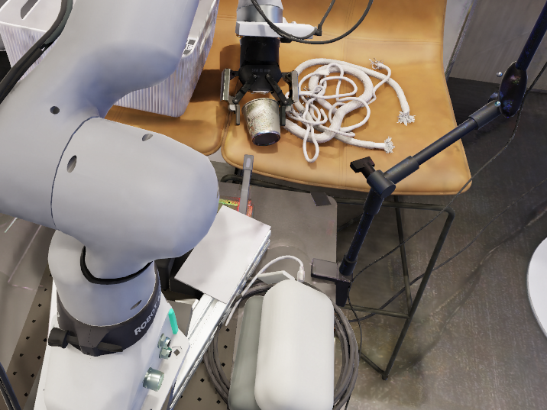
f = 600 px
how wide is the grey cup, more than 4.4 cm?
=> Yes
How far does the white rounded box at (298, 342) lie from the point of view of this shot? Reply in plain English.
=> In camera coordinates, the white rounded box at (298, 342) has a depth of 75 cm.
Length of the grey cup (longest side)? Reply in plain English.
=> Measured end to end, the grey cup is approximately 9 cm.
